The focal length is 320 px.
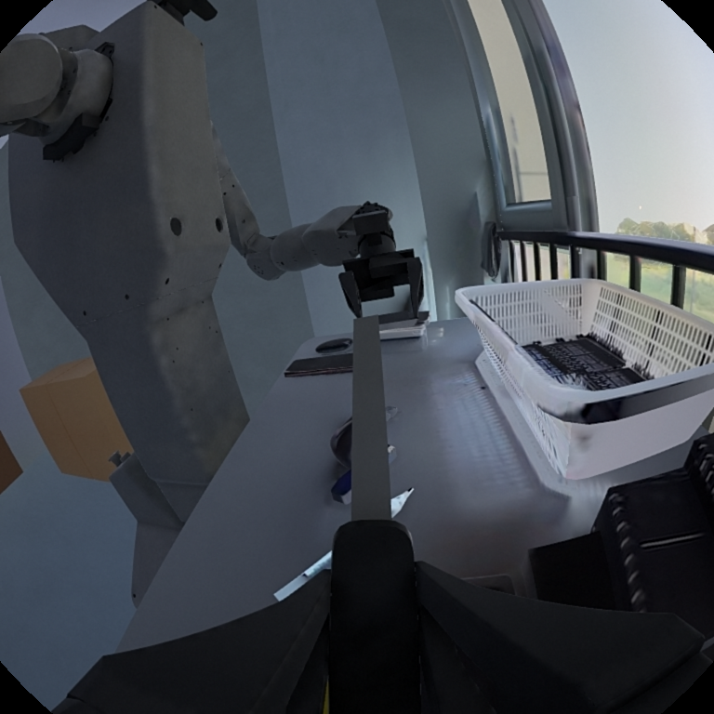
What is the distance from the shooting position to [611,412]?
0.16m

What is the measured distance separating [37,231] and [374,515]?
0.62m

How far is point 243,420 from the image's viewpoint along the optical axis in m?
0.58

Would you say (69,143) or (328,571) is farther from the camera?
(69,143)

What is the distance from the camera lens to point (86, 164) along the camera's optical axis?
0.27 metres

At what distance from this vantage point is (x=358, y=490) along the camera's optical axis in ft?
0.33

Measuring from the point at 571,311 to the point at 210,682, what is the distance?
0.64 m

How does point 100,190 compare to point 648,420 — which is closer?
point 648,420

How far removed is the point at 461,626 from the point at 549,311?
0.58 meters

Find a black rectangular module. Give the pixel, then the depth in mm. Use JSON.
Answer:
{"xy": [573, 354], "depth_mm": 439}

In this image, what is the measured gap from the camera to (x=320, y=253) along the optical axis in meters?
0.61

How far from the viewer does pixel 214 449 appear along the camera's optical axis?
46.5cm

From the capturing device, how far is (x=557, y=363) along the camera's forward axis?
0.42 m

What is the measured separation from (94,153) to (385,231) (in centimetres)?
45.1

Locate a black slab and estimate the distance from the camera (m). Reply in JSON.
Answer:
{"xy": [321, 363], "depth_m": 0.614}

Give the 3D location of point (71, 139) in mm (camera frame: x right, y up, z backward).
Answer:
(-383, 291, -239)

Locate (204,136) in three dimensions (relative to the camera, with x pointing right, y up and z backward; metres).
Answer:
(-0.241, 0.350, -0.389)

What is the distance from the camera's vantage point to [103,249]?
31.9 centimetres

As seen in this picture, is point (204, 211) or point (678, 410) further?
point (204, 211)
